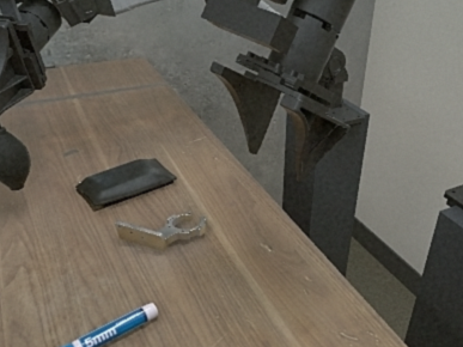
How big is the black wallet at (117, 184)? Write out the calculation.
Physical size ≈ 14.0 cm
Edge pixels: (82, 197), (165, 167)
Size in pixels = √((165 − 82)² + (197 − 167)²) = 88 px
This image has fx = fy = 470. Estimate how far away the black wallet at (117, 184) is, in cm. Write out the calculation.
Depth = focal length × physical size ÷ size in pixels = 470 × 14.0 ÷ 88 = 74.8 cm
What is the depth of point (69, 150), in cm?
86.9
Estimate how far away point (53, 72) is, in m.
1.199
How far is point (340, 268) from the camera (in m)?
1.328
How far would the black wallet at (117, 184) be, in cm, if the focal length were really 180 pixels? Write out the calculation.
Depth = focal length × physical size ÷ size in pixels = 180 × 14.0 ÷ 88 = 28.6 cm
